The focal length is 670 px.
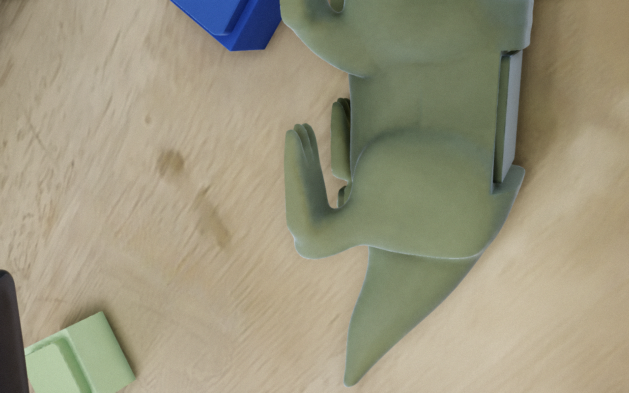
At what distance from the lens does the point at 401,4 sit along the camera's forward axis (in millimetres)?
148

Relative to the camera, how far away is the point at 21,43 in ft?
0.878

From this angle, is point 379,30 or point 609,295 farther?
point 609,295

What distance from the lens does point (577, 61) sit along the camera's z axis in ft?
0.568

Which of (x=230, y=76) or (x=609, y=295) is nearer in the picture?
(x=609, y=295)

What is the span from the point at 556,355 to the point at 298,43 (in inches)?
4.79

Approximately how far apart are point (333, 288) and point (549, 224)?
0.242 ft

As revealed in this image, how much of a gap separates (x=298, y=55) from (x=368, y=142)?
2.27 inches

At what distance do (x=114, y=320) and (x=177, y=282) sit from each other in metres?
0.041

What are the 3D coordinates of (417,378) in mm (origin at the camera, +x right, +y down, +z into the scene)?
(33, 59, 216)

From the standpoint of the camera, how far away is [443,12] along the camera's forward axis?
14.5 centimetres

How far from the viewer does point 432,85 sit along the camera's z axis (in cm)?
15.5

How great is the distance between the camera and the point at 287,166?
167 millimetres

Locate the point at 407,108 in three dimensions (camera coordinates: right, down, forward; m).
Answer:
(0.022, -0.021, 0.160)

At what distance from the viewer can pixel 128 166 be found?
0.836 ft

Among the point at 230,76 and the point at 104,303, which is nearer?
the point at 230,76

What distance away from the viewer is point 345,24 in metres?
0.157
